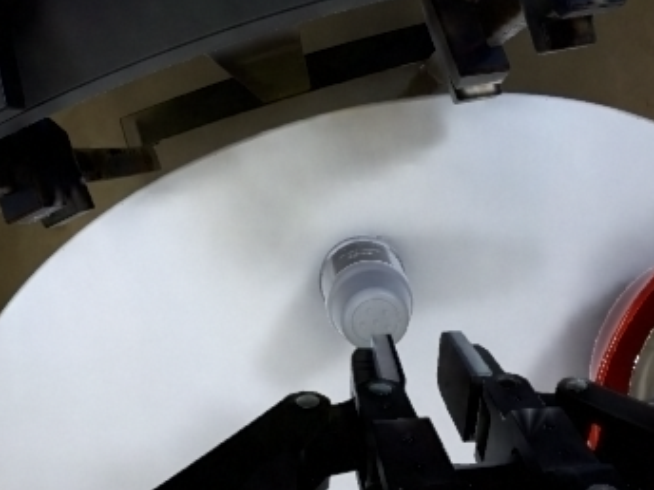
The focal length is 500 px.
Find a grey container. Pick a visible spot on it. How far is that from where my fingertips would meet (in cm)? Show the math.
Where the fingertips would meet: at (412, 359), depth ≈ 16.4 cm
Grey container: at (358, 268), depth ≈ 21.4 cm
Ahead = object depth − fingertip depth = 21.4 − 16.4 = 5.0 cm
Right of the fingertips ≈ -1.4 cm
Down from the fingertips ≈ -2.8 cm
Distance = √(ahead² + right² + down²) = √(5.0² + (-1.4)² + (-2.8)²) = 5.9 cm
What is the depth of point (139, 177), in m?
1.001
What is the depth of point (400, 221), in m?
0.263
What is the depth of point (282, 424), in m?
0.104
